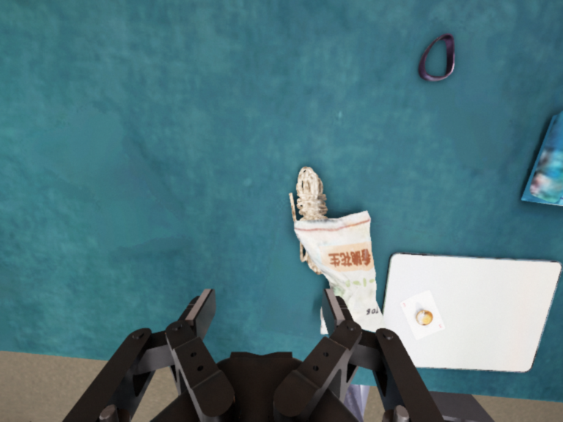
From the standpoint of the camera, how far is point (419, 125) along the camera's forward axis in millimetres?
328

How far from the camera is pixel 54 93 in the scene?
1.043ft

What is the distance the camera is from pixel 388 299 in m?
0.375

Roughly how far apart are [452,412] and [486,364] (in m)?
0.142

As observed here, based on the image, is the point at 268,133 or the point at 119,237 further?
the point at 119,237

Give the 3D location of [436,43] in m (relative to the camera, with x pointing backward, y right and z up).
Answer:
(-0.308, 0.228, 0.247)

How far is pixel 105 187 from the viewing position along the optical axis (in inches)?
13.52

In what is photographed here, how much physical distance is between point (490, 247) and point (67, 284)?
749 mm

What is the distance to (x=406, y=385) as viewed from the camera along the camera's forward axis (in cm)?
8.8

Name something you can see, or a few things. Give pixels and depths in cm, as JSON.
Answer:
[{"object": "playing card", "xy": [411, 310], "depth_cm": 37.9}, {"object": "dark wristband", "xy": [424, 75], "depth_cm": 30.8}, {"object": "white snack bag", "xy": [319, 237], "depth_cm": 31.0}, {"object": "white board", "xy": [512, 302], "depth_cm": 37.7}]

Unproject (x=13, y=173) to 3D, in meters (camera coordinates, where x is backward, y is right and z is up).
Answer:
(-0.339, -0.434, 0.061)

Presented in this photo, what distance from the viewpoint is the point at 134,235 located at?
0.358 meters

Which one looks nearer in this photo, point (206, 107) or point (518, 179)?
point (206, 107)

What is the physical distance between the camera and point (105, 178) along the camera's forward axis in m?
0.341

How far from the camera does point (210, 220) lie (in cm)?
35.4

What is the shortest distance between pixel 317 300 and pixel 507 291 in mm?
338

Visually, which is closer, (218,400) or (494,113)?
(218,400)

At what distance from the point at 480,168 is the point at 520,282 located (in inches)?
8.73
